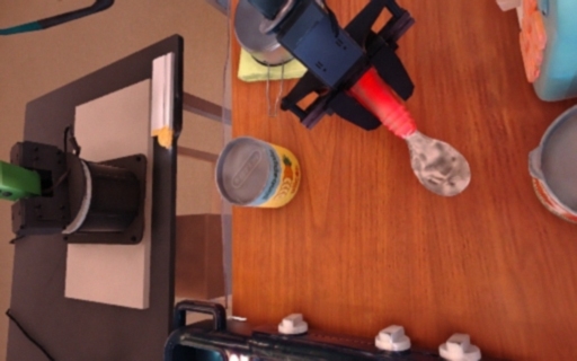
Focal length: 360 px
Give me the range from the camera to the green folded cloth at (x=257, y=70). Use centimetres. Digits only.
39.8

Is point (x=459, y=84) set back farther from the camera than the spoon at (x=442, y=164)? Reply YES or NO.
YES

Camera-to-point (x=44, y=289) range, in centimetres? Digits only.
63.5

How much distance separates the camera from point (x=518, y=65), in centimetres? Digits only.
26.9

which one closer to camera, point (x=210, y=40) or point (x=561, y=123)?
point (x=561, y=123)

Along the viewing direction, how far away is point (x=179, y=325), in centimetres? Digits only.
38.2

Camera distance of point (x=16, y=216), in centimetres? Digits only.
38.2

